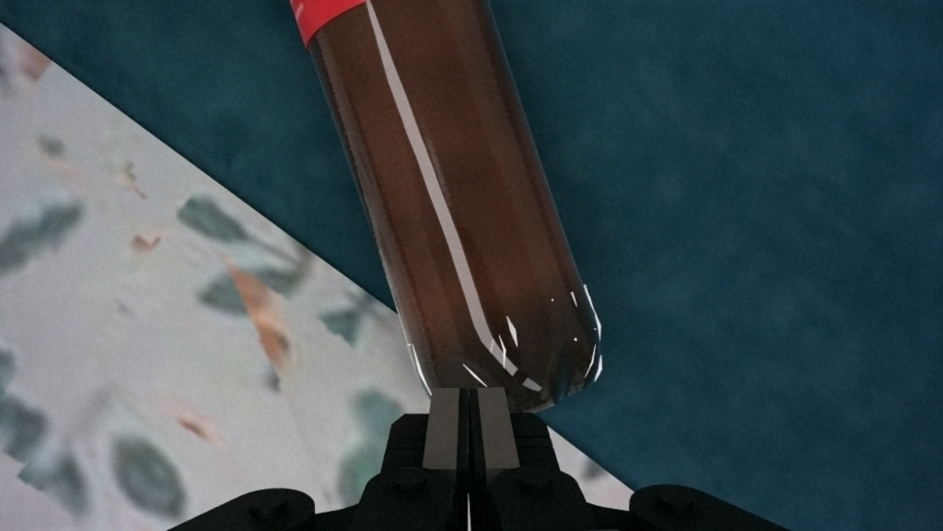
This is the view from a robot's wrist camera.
Input: Forward gap along the tool axis between gripper tips and the spot at pixel (915,371)? (Unit: centimeters)
Output: The spot at pixel (915,371) is 13.2 cm ahead.
Input: distance left right from fingers to the spot at pixel (915,371)? (Unit: centimeters)
Output: Best guess: 15.8 cm to the right.
Input: Which direction, left or right, aligns the end effector with the spot at pixel (815,324)?
Output: It's right for the spot at pixel (815,324).
Input: Determine whether the spot at pixel (829,202) is within 8.6 cm of the end-effector fingertips. Answer yes or no.
Output: no
Input: How far should the end effector advance along its axis to be level with the spot at pixel (815,324)? (Unit: centimeters)
Output: 13.6 cm.
